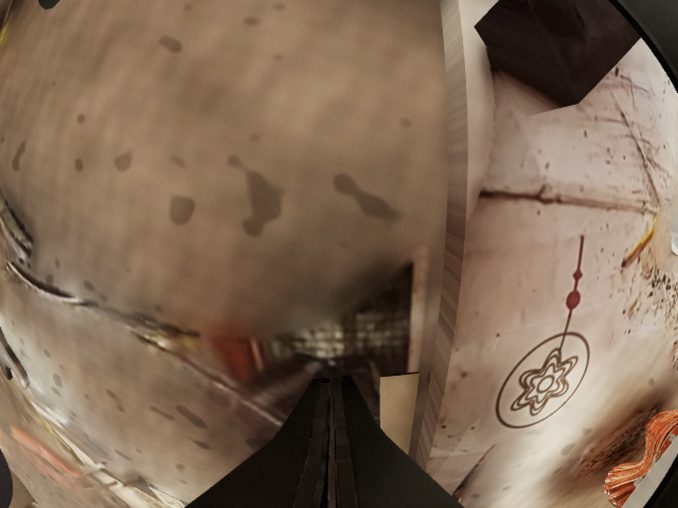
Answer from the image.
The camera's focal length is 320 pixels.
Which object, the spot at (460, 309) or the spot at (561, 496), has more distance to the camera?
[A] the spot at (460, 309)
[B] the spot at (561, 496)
[B] the spot at (561, 496)
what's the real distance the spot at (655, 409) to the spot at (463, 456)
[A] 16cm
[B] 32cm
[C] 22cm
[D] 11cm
[D] 11cm
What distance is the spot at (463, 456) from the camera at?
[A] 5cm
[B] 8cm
[B] 8cm
